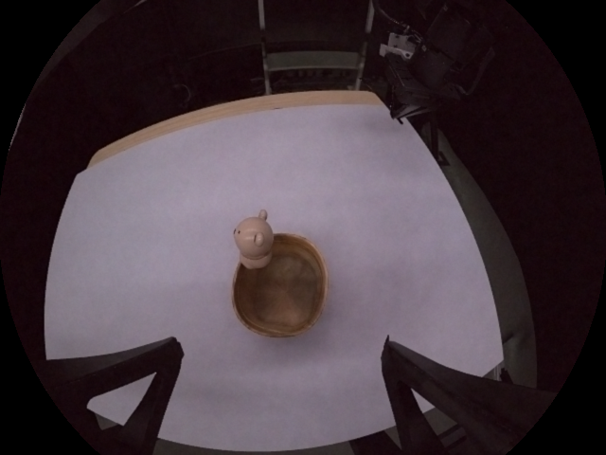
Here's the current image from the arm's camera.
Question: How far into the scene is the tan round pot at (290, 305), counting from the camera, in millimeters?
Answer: It's about 195 mm away.

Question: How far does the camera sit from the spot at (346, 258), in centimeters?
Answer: Approximately 22.7 cm.

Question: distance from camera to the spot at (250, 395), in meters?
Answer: Approximately 0.161 m.

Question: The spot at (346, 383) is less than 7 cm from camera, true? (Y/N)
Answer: N

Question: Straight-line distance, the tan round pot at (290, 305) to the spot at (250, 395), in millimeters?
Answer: approx 109 mm

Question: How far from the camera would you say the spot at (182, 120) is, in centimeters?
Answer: About 37.7 cm from the camera.

